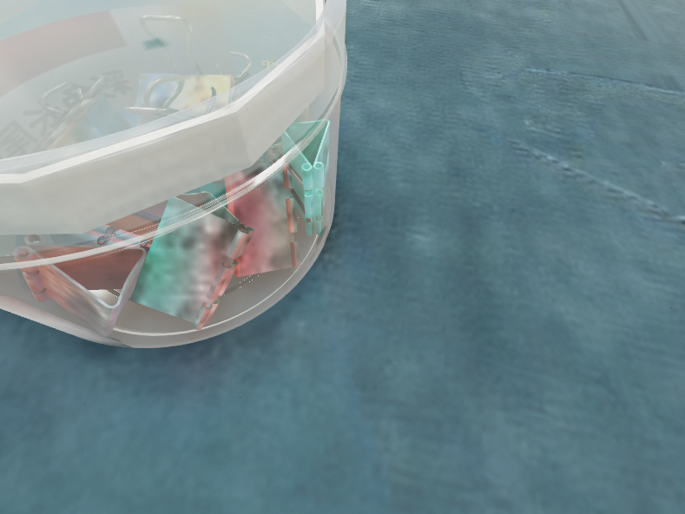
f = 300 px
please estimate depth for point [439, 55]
Its depth is about 6.7 inches.

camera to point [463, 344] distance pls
3.7 inches, roughly.

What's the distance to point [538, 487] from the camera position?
3.1 inches from the camera.

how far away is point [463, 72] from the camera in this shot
It's 6.4 inches away.

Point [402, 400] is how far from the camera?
Its depth is about 3.4 inches.

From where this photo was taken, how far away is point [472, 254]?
Somewhere near 4.2 inches.

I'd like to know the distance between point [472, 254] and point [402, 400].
Close to 2.1 inches.

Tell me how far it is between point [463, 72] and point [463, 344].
Roughly 5.9 inches.

